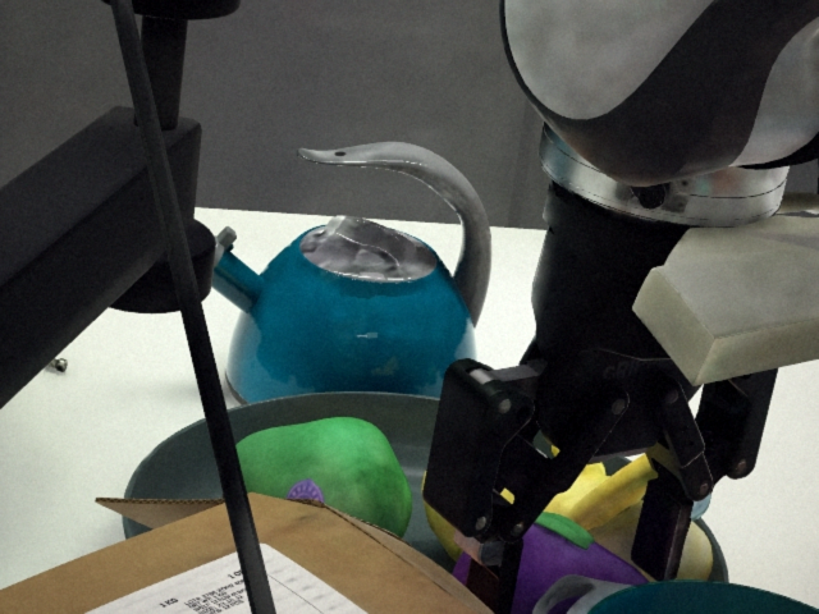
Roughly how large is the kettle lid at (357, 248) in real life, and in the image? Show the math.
Actual span ≈ 6.5 cm
Endpoints: (309, 232), (431, 273)
Span in the image = √((431 − 309)² + (273 − 232)²) = 129 px
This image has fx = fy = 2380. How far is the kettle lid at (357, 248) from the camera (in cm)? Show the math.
Depth = focal length × actual span ÷ span in the image = 2380 × 6.5 ÷ 129 = 119.9 cm
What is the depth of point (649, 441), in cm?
88.5
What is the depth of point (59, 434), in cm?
109.2
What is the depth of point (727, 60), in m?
0.637
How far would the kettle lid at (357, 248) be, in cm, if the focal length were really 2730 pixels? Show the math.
Depth = focal length × actual span ÷ span in the image = 2730 × 6.5 ÷ 129 = 137.6 cm
